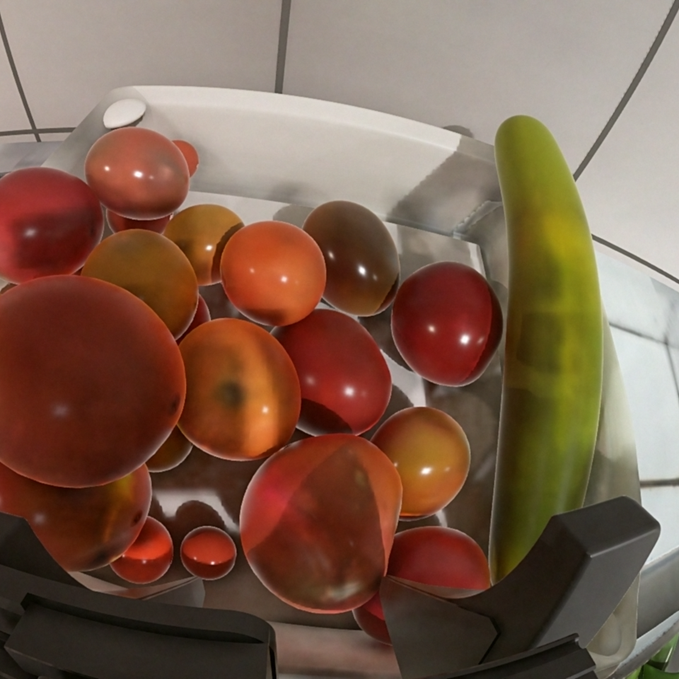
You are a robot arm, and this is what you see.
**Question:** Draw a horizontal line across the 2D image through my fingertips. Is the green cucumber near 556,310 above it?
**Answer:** yes

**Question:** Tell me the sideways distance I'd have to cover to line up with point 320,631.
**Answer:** right: 1.6 cm

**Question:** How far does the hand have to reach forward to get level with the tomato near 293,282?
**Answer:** 7.5 cm

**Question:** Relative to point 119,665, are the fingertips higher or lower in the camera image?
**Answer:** higher

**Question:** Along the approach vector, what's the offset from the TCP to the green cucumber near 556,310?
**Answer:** 7.3 cm

